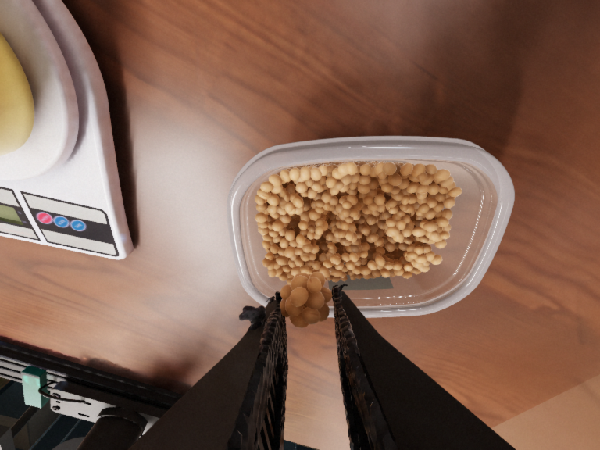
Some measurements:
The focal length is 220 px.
### Which horizontal and vertical shift centers the end effector on the soybean handful @ (x=276, y=223) (cm)?
left: 2.0 / up: 1.4

### How far forward until the jaws are level with the soybean handful @ (x=276, y=223) (cm)? Number only.
6.2

